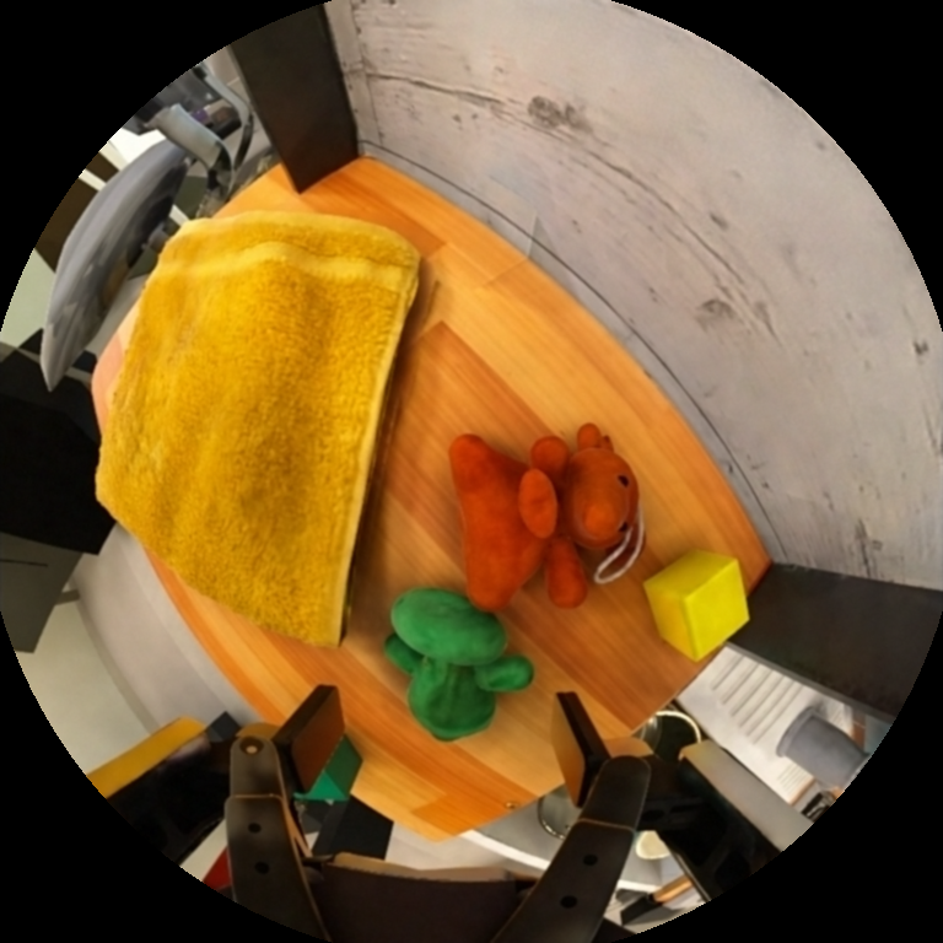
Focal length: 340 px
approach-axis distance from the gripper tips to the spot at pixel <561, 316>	0.6 inches
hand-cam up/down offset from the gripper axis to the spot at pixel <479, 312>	6.0 inches up
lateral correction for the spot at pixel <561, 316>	1.9 inches right
